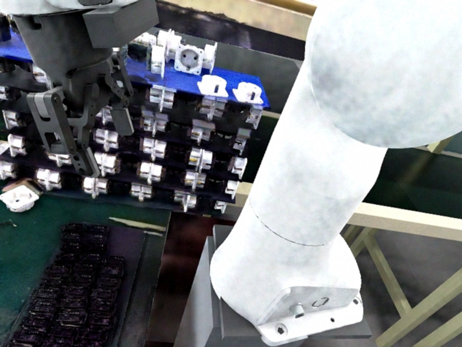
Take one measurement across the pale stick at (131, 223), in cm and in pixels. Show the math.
True size ≈ 10.8 cm
Endpoints: (108, 219), (166, 229)
Size in the image = √((166 - 108)² + (229 - 219)²) = 59 px
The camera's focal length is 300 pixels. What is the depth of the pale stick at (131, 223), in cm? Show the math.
Distance = focal length · true size / size in the image = 300 · 10.8 / 59 = 54.9 cm
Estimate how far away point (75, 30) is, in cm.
26.1
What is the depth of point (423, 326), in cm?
148.3
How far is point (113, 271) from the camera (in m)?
0.479
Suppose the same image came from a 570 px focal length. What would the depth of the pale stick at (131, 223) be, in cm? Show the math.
Distance = focal length · true size / size in the image = 570 · 10.8 / 59 = 104.3 cm
